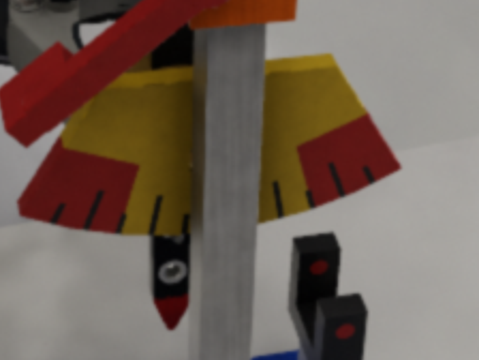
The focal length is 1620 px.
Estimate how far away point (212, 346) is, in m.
0.417
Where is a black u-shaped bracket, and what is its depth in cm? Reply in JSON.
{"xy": [330, 326], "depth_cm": 50.6}
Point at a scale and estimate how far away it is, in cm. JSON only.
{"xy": [137, 155], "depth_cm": 39.4}
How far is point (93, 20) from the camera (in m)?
0.605
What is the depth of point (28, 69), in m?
0.355
